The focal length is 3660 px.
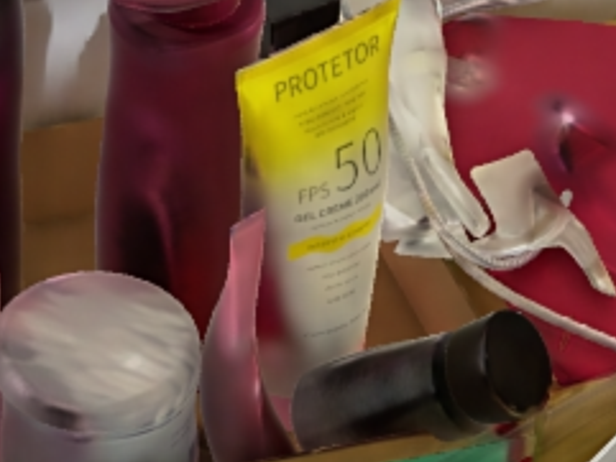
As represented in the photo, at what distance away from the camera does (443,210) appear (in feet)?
4.471

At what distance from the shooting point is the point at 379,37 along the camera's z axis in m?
1.301

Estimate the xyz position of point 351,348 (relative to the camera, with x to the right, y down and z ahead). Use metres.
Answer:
(0.016, 0.044, 1.364)

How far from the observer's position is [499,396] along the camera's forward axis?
1293 mm

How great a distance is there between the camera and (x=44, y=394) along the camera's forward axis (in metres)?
1.278

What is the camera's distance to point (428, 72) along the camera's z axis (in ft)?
4.635

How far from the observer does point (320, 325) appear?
4.422 ft

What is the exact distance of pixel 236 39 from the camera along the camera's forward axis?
1.290 meters

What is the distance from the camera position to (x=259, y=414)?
1299mm

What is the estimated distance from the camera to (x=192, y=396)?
4.275ft
